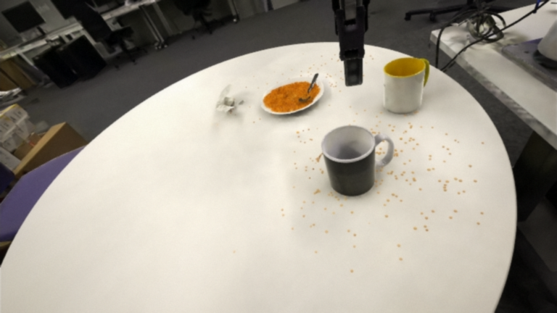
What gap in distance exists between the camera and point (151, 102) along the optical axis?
3.365 feet

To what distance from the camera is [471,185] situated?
41.9cm

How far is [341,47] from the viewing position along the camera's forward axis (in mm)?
269

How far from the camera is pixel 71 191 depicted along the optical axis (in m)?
0.731

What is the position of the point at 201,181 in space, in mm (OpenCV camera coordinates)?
(-187, 61, 609)

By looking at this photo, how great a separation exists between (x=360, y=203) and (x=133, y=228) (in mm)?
487

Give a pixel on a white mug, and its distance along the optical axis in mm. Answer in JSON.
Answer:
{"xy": [402, 71], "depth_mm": 586}

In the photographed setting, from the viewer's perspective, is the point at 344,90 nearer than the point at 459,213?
No

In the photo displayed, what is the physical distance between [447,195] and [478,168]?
82mm

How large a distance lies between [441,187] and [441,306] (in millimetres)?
192

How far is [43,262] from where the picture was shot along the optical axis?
0.562m

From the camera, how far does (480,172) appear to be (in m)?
0.432

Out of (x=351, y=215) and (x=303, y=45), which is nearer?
(x=351, y=215)

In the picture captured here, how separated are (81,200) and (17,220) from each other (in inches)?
25.04

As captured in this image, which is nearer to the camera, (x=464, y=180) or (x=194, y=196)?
(x=464, y=180)

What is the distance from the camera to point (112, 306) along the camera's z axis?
443 mm

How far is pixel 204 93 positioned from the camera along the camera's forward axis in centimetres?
95.2

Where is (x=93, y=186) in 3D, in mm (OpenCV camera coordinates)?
(-529, 86, 719)

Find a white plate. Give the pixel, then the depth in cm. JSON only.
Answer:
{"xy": [291, 80], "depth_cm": 80.2}

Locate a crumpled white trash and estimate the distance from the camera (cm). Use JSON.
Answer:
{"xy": [224, 101], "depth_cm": 80.0}
